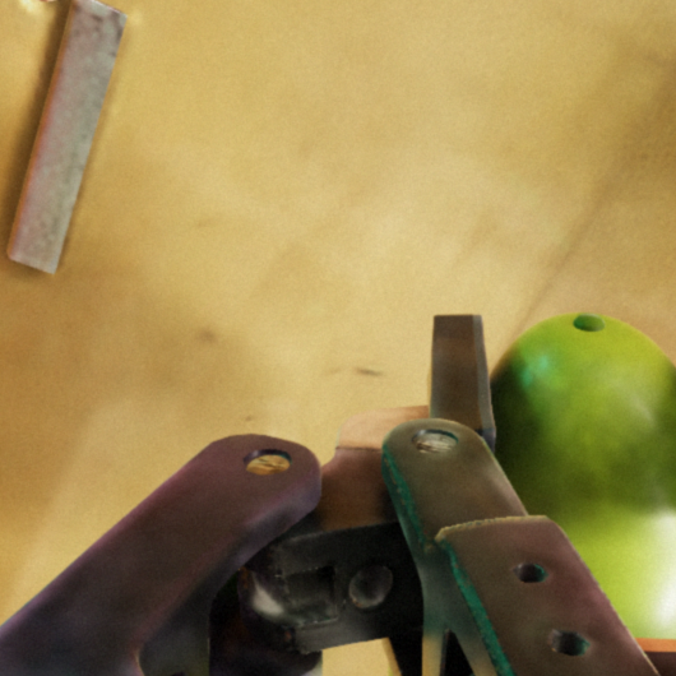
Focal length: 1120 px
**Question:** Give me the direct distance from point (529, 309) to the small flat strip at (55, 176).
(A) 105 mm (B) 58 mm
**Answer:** (A)

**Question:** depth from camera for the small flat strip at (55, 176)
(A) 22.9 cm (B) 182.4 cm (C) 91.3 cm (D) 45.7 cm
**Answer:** (A)

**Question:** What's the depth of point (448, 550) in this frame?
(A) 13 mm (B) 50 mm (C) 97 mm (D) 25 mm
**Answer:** (C)

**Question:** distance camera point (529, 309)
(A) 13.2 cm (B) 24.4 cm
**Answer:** (B)

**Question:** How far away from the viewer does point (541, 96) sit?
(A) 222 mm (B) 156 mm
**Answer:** (A)

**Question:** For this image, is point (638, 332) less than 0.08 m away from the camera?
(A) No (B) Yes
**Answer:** (A)

